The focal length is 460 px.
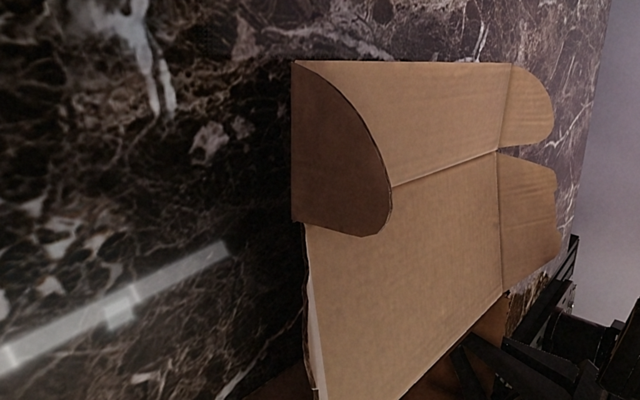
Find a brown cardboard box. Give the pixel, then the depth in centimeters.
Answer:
(400, 184), 19.6 centimeters

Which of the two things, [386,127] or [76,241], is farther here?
[386,127]

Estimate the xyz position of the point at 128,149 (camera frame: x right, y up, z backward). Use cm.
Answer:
(-5.6, 1.5, -13.5)

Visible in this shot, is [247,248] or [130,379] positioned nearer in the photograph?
[130,379]

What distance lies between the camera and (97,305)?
0.139 metres

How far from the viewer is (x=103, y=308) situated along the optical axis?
14.0 cm

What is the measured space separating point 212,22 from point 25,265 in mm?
89

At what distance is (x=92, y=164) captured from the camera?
0.420 ft

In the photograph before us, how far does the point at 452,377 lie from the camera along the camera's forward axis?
1.082 feet

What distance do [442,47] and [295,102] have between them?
6.44 inches

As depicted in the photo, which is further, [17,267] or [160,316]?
[160,316]

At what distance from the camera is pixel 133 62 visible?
131 millimetres

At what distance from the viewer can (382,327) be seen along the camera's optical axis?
0.188 metres

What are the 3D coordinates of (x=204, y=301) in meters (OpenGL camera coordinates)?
(-0.043, -0.037, -0.170)

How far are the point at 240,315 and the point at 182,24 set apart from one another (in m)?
0.111

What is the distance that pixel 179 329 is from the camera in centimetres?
16.4

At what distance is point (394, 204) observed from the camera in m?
0.192

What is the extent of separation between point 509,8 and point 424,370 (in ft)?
0.843
